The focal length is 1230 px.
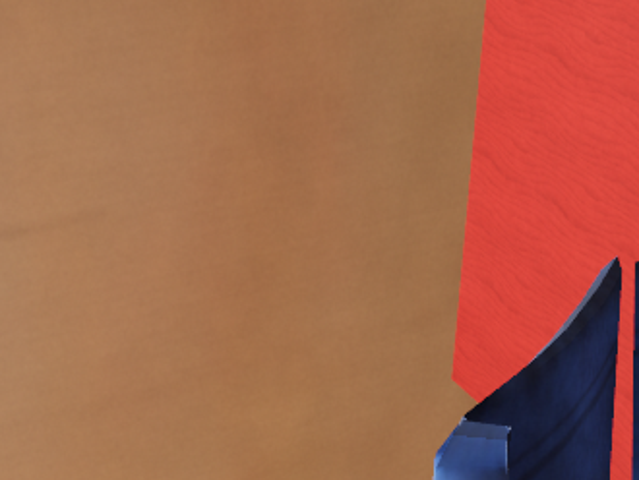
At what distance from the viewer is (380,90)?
0.821 metres

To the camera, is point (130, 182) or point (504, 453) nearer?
point (504, 453)

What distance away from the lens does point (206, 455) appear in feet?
2.831

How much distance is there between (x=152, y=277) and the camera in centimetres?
79.5

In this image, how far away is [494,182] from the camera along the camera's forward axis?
0.726 metres

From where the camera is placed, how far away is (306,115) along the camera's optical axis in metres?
0.803

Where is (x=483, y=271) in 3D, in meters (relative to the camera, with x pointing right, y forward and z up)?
(0.101, 0.757, -0.020)

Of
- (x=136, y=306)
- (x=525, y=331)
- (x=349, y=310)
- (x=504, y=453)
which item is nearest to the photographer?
(x=504, y=453)

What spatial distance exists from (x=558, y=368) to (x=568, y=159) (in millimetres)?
478

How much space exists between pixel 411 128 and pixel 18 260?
0.895 ft

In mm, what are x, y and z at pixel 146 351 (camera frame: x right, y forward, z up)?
(-113, 812, -73)

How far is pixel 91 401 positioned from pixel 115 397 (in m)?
0.015

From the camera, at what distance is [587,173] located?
25.50 inches

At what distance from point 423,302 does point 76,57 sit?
1.036ft

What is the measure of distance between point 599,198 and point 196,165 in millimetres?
263

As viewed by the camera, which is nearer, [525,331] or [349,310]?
[525,331]

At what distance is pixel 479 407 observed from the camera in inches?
6.91

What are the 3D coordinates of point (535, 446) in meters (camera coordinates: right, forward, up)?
(0.034, 0.193, -0.033)

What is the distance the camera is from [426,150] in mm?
855

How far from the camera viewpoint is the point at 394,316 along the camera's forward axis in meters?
0.894

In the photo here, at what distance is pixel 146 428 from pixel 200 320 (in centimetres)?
8.3

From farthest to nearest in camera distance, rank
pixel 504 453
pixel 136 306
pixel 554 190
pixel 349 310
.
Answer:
pixel 349 310 → pixel 136 306 → pixel 554 190 → pixel 504 453

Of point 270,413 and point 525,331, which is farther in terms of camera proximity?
point 270,413
